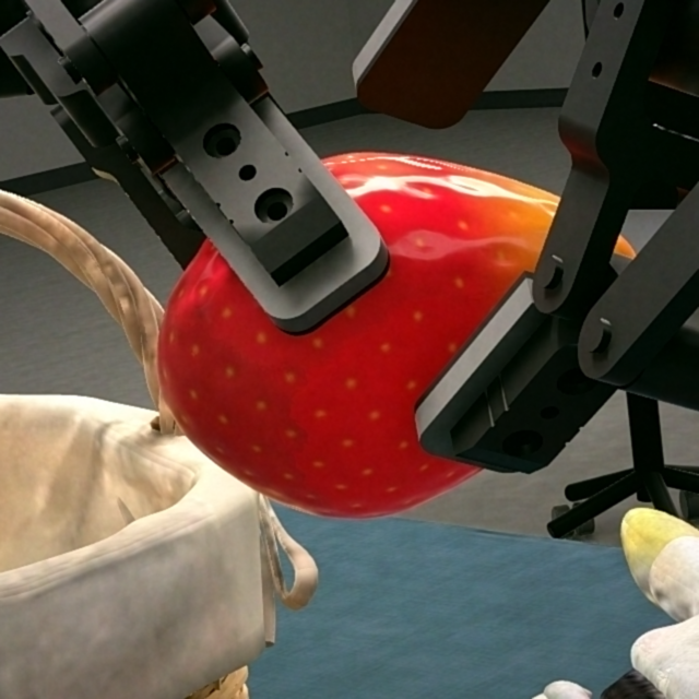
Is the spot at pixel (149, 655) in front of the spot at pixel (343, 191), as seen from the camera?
No.
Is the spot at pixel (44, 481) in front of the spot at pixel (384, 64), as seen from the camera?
No.
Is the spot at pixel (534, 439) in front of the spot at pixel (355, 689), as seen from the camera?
Yes.
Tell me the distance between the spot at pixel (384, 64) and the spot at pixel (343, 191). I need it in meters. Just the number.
0.052
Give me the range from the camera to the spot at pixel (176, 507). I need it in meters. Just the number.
0.632
